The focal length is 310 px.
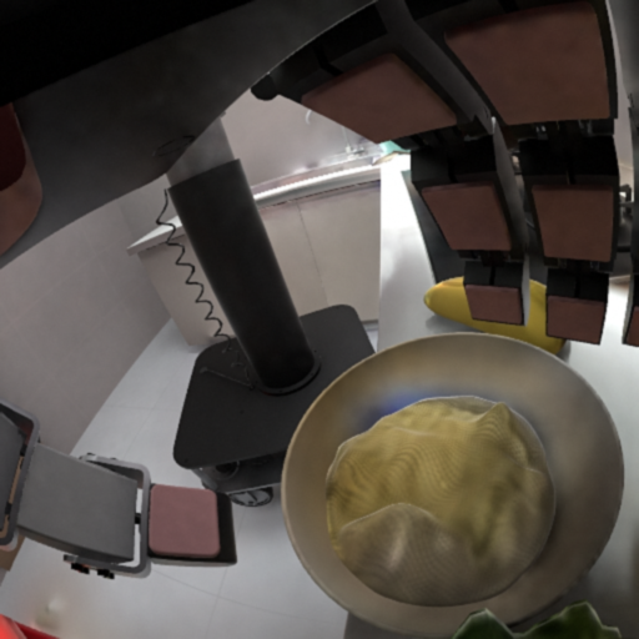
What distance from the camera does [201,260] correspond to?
0.623 m

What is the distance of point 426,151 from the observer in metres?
0.083

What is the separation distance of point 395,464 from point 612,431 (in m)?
0.100

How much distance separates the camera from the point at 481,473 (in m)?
0.114

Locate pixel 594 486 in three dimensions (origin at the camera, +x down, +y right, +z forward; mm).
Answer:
(70, 116, 81)

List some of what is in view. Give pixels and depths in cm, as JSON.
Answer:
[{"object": "pale yellow food", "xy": [407, 513], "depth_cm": 9.7}]

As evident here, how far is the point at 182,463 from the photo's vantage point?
67.9 centimetres

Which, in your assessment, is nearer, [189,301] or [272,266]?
[272,266]

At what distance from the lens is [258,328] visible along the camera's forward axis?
0.699m

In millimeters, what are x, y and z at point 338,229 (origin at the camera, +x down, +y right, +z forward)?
(-380, 81, 1273)

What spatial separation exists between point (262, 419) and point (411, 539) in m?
0.694

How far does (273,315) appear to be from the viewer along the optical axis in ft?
2.292

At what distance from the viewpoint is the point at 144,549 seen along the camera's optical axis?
0.196ft

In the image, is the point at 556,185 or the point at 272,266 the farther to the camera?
the point at 272,266

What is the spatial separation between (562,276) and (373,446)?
4.44 inches

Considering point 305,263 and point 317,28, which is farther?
point 305,263

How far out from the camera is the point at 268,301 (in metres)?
0.680

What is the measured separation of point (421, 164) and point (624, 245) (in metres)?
0.374
